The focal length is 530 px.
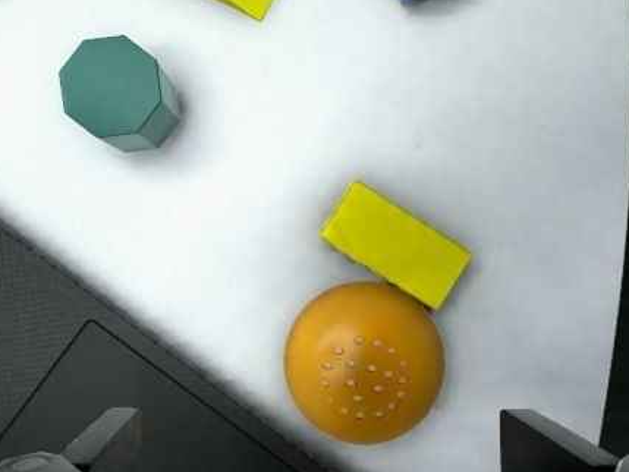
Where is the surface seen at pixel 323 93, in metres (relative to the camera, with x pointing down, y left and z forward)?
(-0.065, -0.003, 0.241)

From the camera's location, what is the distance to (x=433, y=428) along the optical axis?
0.247 metres

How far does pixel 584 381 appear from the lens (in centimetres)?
25.4

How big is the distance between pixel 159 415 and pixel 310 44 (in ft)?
0.579

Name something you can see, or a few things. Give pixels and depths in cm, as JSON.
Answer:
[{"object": "green octagonal block", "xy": [128, 118], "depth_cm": 19.4}, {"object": "orange toy bun", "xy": [376, 343], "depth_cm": 22.4}]

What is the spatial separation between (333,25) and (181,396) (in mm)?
178

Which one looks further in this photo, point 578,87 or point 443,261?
point 578,87

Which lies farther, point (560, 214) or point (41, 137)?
point (560, 214)

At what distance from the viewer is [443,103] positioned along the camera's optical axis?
247mm

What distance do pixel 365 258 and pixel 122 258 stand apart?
0.108 m

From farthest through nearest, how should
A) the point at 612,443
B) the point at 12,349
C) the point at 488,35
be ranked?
the point at 612,443 > the point at 488,35 > the point at 12,349

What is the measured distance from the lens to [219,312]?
23.8 centimetres

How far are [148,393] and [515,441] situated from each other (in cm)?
15.3

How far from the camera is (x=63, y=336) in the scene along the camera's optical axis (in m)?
0.217

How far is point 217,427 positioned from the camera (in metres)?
0.224

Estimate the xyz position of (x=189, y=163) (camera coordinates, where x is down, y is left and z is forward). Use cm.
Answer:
(-3.3, 5.7, 23.6)

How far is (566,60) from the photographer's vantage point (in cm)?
25.2

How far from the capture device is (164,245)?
0.235 m
